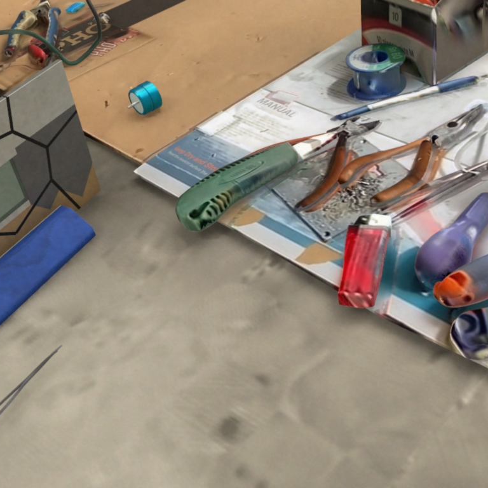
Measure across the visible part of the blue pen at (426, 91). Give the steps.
Physical size ~ 13.6 cm
Edges: (332, 117), (479, 78)
Apparent size = sqrt((479 - 332)**2 + (117 - 78)**2) = 152 px
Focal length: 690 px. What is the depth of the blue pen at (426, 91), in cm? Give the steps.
Depth = focal length * physical size / apparent size = 690 * 13.6 / 152 = 61.7 cm
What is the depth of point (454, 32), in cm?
60.5
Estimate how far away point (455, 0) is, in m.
0.589
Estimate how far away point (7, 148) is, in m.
0.467
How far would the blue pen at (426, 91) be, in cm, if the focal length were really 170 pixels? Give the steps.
Depth = focal length * physical size / apparent size = 170 * 13.6 / 152 = 15.2 cm
